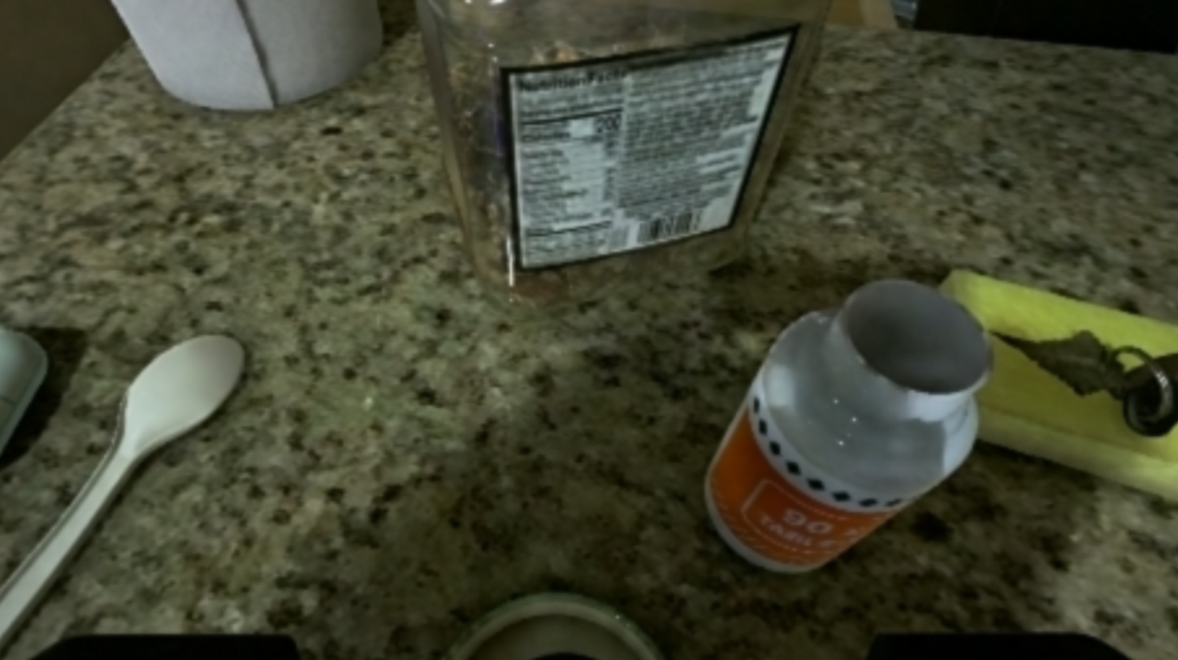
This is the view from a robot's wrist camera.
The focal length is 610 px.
how far is it the keys seen at column 1148, row 391 to the white bottle seen at column 893, row 409
Answer:
162 millimeters
how far is it the white spoon seen at column 162, row 396 to the clear container seen at column 622, row 74
Answer:
195 millimeters
Tell me how far into the scene the clear container seen at column 622, row 74 sits, measured from the camera.
Answer:
174 millimeters
What's the actual width across the white bottle seen at column 893, row 409?
Answer:
49 millimeters
Pick the farther one: the keys or the white bottle seen at column 893, row 409.
Answer:
The keys
